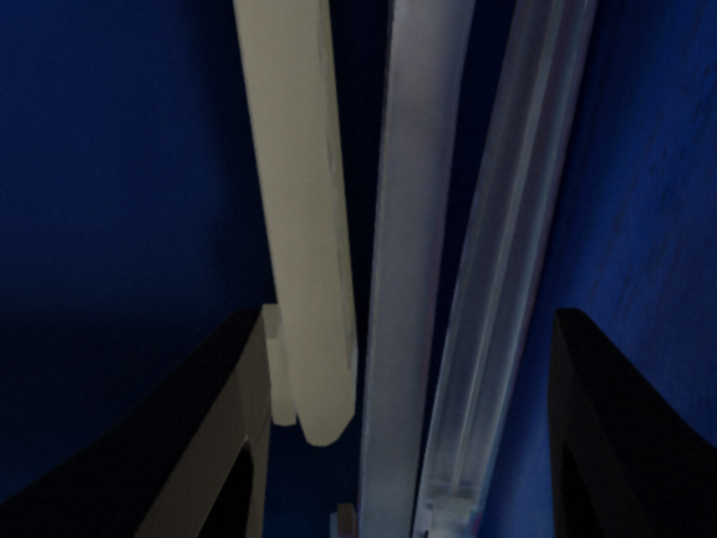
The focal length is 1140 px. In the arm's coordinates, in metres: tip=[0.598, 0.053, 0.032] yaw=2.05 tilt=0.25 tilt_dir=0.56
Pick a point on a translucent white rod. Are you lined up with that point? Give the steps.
Translucent white rod: pixel (417, 70)
Where the gripper would land: (405, 23)
Offset right in the image ≈ 0.002 m
Offset up in the image ≈ -0.012 m
Image right, in the arm's axes = (cos(yaw), sin(yaw)) = (cos(2.05), sin(2.05)) = (-0.461, 0.887)
Image up, in the arm's axes = (-sin(yaw), cos(yaw)) = (-0.887, -0.461)
Move = offset right × image right + offset up × image up = 0.002 × (-0.461, 0.887) + (-0.012) × (-0.887, -0.461) = (0.010, 0.007) m
New position = tip + move = (0.598, 0.053) + (0.010, 0.007) = (0.608, 0.060) m
Length of the move = √(0.010² + 0.007²) = 0.012 m
Lined up (within 0.02 m)? 0.012 < 0.02, so yes
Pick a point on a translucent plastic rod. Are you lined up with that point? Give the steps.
Translucent plastic rod: pixel (528, 151)
Where the gripper would land: (405, 23)
Offset right in the image ≈ 0.020 m
Offset up in the image ≈ -0.031 m
Image right, in the arm's axes = (cos(yaw), sin(yaw)) = (cos(2.05), sin(2.05)) = (-0.461, 0.887)
Image up, in the arm's axes = (-sin(yaw), cos(yaw)) = (-0.887, -0.461)
Move = offset right × image right + offset up × image up = 0.020 × (-0.461, 0.887) + (-0.031) × (-0.887, -0.461) = (0.018, 0.032) m
New position = tip + move = (0.598, 0.053) + (0.018, 0.032) = (0.616, 0.085) m
Length of the move = √(0.018² + 0.032²) = 0.037 m
Lined up (within 0.02 m)? 0.037 ≥ 0.02, so no
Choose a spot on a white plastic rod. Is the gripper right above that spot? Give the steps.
White plastic rod: pixel (296, 117)
Where the gripper would land: (405, 23)
Offset right in the image ≈ -0.018 m
Offset up in the image ≈ -0.021 m
Image right, in the arm's axes = (cos(yaw), sin(yaw)) = (cos(2.05), sin(2.05)) = (-0.461, 0.887)
Image up, in the arm's axes = (-sin(yaw), cos(yaw)) = (-0.887, -0.461)
Move = offset right × image right + offset up × image up = -0.018 × (-0.461, 0.887) + (-0.021) × (-0.887, -0.461) = (0.027, -0.006) m
New position = tip + move = (0.598, 0.053) + (0.027, -0.006) = (0.625, 0.047) m
Length of the move = √(0.027² + (-0.006)²) = 0.028 m
Lined up (within 0.02 m)? 0.028 ≥ 0.02, so no
